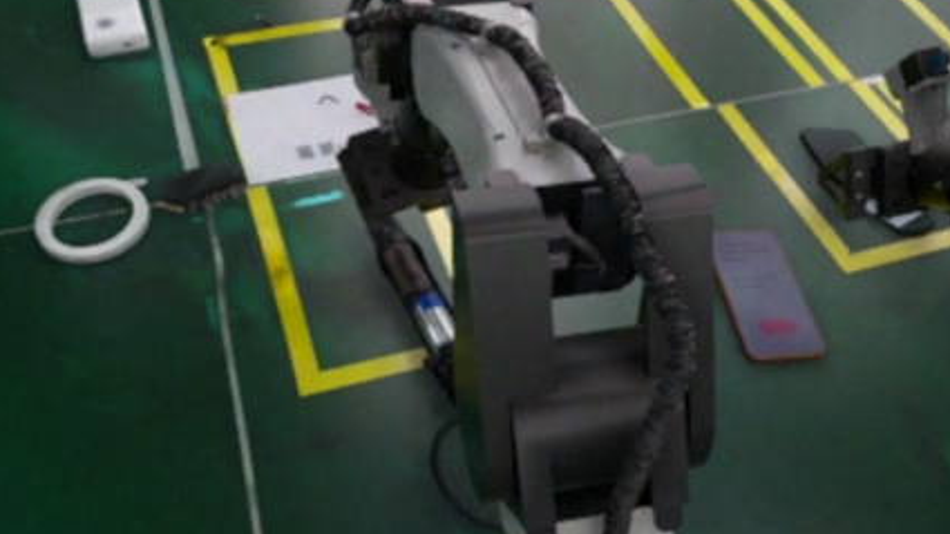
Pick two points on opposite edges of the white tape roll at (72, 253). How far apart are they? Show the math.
True size ~ 10.6 cm
Edge pixels: (35, 221), (146, 221)
Apparent size = 146 - 35 = 111 px
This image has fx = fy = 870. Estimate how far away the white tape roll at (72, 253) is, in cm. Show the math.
Distance = focal length * true size / apparent size = 870 * 10.6 / 111 = 83.1 cm
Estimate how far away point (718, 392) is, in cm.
74.9
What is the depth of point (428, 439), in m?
0.714
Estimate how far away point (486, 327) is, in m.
0.307
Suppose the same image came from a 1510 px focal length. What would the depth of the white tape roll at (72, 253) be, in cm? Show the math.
Distance = focal length * true size / apparent size = 1510 * 10.6 / 111 = 144.2 cm
